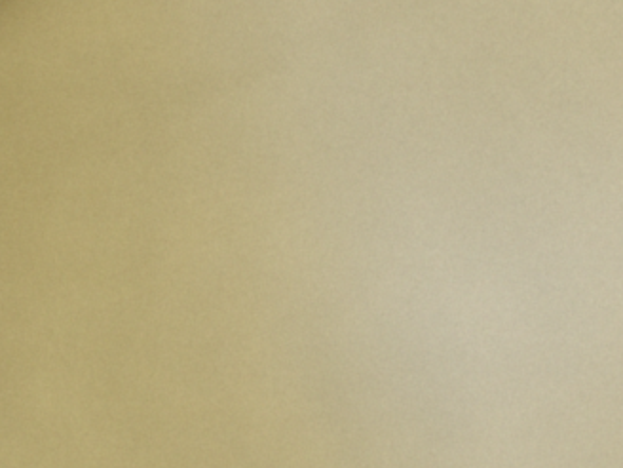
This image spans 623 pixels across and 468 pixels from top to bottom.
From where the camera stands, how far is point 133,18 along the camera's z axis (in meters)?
0.125

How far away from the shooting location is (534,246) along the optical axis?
0.446 feet

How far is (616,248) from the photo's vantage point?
0.448ft

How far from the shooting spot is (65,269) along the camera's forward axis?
0.435ft

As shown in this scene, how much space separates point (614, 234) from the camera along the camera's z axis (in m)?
0.136

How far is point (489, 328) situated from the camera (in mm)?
138

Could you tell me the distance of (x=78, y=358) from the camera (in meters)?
0.136

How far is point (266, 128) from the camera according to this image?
0.130 meters
